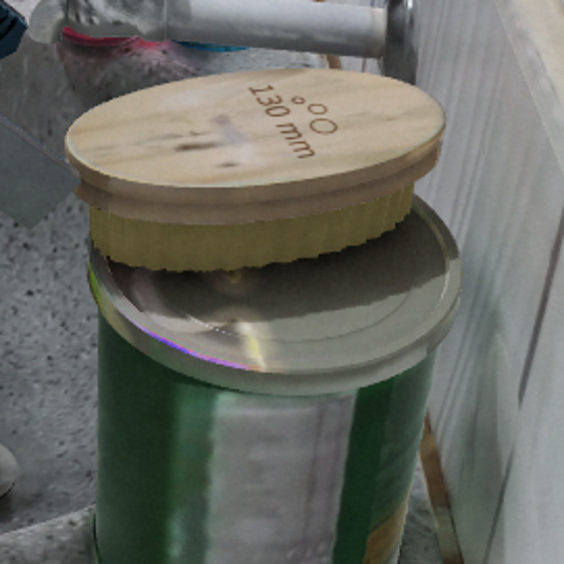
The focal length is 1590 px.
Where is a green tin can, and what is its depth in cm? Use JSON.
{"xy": [252, 344], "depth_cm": 52.7}
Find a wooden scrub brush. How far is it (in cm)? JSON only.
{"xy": [296, 190], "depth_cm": 52.6}
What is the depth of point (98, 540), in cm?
63.7
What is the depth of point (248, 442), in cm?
54.2
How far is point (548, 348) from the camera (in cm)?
53.9
